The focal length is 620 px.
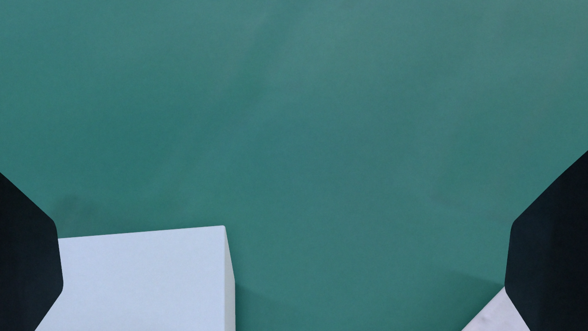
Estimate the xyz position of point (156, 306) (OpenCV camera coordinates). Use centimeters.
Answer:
(-3.7, 3.8, 16.7)

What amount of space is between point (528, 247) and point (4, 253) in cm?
7.0

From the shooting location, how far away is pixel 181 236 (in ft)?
0.60

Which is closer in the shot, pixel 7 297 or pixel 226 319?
pixel 7 297

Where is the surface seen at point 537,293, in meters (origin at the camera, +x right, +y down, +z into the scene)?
(0.033, 0.017, 0.085)

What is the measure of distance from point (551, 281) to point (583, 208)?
0.52 inches

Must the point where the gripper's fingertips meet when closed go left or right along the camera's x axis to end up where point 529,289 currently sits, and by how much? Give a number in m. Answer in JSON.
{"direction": "right", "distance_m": 0.035}

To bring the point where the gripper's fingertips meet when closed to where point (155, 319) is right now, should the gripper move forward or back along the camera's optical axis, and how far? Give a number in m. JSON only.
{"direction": "forward", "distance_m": 0.068}

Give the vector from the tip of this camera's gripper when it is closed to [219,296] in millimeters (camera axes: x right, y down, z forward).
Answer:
(-19, 22, 72)

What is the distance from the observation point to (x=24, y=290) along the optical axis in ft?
0.28

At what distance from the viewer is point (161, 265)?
17.7 centimetres

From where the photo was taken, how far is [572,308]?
7.5 cm

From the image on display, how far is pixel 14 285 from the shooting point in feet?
0.27

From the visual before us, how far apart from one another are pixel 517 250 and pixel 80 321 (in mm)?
119

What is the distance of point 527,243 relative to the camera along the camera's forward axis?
89mm

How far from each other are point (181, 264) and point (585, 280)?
0.409ft

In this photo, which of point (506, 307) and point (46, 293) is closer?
point (46, 293)

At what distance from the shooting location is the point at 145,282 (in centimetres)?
17.3

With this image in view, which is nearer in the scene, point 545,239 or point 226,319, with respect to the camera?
point 545,239

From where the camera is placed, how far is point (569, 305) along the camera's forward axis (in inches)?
2.99

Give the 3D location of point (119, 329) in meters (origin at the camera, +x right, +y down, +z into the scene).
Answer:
(-0.046, 0.043, 0.163)

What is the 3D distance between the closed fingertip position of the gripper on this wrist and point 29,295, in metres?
0.04

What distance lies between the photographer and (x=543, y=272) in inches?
3.26
